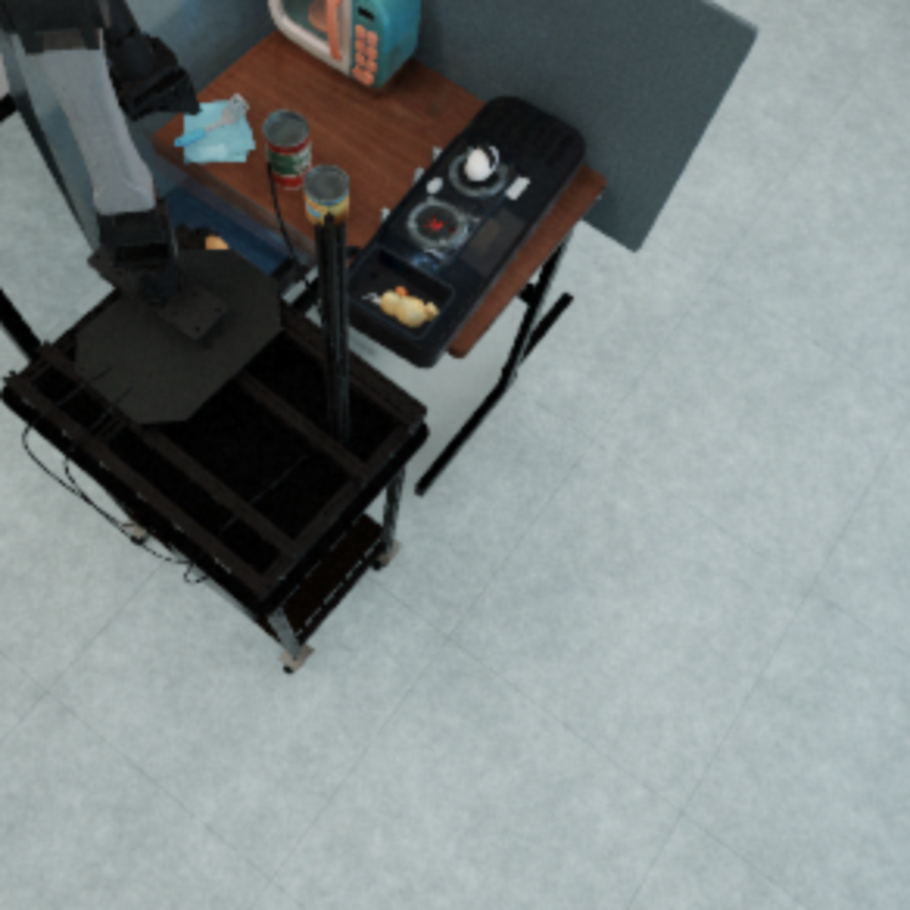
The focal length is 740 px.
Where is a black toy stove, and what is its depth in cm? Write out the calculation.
Location: (465, 257)
Endpoints: (411, 189), (510, 263)
Apparent span = √((510 − 411)² + (263 − 189)²) = 124 px
Real span ≈ 18.3 cm
Distance from the camera = focal length × real span ÷ apparent span = 740 × 18.3 ÷ 124 = 109.2 cm
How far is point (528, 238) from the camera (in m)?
1.097
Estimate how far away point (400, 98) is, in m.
1.179
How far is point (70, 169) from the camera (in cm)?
113.9
